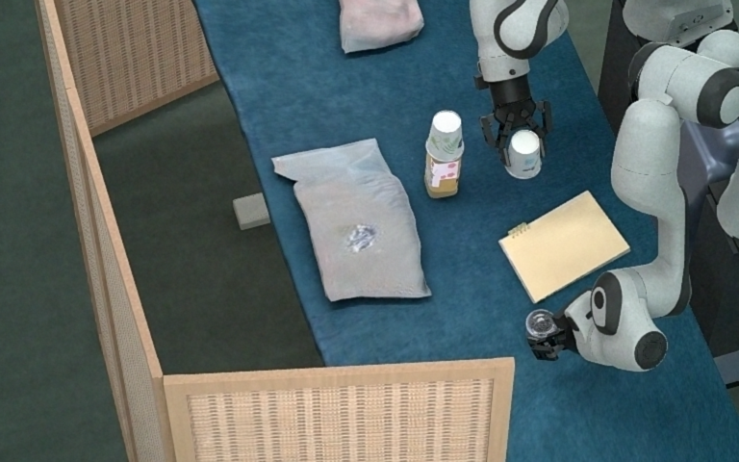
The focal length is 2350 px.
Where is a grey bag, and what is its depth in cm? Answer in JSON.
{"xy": [355, 230], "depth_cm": 447.0}
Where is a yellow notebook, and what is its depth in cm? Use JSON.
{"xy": [552, 260], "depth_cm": 448.9}
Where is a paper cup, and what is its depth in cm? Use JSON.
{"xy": [443, 127], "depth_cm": 440.2}
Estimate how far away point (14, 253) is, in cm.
536.7
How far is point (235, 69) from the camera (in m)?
4.723
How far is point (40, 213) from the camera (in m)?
5.424
